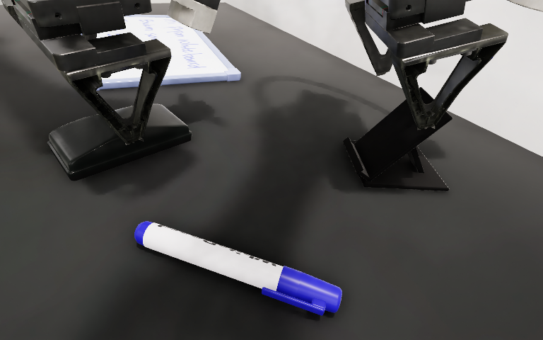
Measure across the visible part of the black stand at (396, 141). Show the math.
Actual size ≈ 8.1 cm
Edge pixels: (394, 188), (399, 104)
Size in the image = √((399 - 394)² + (188 - 104)²) = 84 px
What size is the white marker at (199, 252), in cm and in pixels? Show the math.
Actual size ≈ 9.5 cm
Edge pixels: (135, 230), (278, 279)
Size in the image = √((278 - 135)² + (279 - 230)²) = 151 px
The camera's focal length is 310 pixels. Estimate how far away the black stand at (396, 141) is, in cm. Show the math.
Depth = focal length × actual size / size in the image = 310 × 8.1 / 84 = 29.9 cm
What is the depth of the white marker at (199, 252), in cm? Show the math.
Depth = focal length × actual size / size in the image = 310 × 9.5 / 151 = 19.5 cm
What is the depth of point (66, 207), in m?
0.22
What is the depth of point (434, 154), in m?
0.34
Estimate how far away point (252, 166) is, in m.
0.29
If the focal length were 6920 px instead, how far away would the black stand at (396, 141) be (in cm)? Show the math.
Depth = focal length × actual size / size in the image = 6920 × 8.1 / 84 = 667.3 cm
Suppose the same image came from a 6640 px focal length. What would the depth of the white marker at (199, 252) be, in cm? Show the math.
Depth = focal length × actual size / size in the image = 6640 × 9.5 / 151 = 417.7 cm
